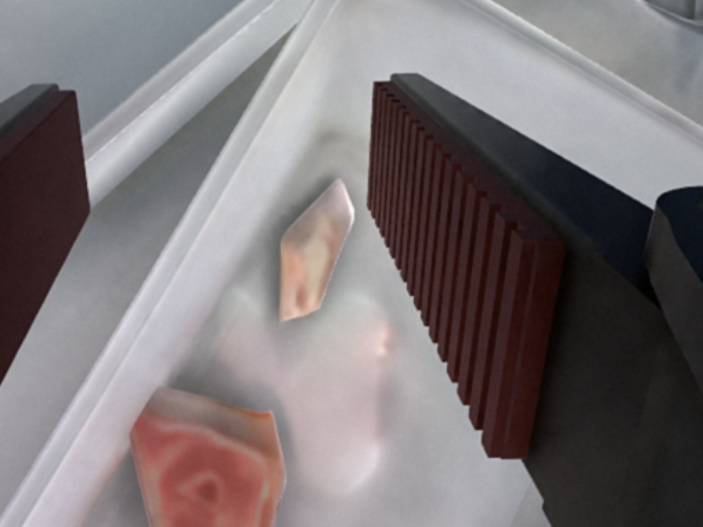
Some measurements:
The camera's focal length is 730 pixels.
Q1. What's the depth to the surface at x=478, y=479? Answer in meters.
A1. roughly 0.350 meters

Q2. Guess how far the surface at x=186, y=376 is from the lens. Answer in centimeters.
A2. roughly 31.6 centimeters

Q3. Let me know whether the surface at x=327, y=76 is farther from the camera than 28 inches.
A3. no

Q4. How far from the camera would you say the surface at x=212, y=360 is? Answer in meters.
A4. roughly 0.321 meters

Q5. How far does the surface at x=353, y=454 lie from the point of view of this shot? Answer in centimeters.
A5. roughly 33.5 centimeters

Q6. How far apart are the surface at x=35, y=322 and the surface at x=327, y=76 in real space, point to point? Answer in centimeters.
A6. roughly 15.3 centimeters

